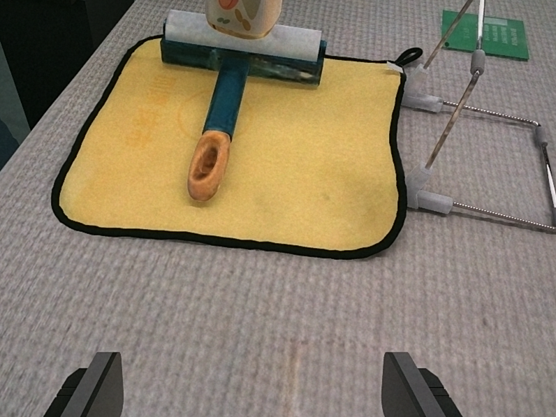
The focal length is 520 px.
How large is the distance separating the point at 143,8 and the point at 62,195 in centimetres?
31.0

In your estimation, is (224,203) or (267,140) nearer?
(224,203)

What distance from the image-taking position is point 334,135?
1.596 feet

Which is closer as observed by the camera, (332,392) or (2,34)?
(332,392)

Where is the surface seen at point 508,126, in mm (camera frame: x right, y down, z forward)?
(227, -81, 527)

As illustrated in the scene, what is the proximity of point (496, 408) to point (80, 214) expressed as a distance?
322 millimetres

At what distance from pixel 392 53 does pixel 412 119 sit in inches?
4.64

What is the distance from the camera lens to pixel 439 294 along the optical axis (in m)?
0.387

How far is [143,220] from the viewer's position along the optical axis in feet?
1.316

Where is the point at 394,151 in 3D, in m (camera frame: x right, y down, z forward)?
(0.105, -0.051, 0.472)

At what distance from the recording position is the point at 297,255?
39.7 cm

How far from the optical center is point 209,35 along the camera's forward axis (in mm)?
504

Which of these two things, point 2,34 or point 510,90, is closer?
point 510,90

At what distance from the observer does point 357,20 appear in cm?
64.1

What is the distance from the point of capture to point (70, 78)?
716 millimetres

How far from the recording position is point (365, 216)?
41.5cm

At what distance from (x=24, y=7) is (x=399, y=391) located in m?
0.682
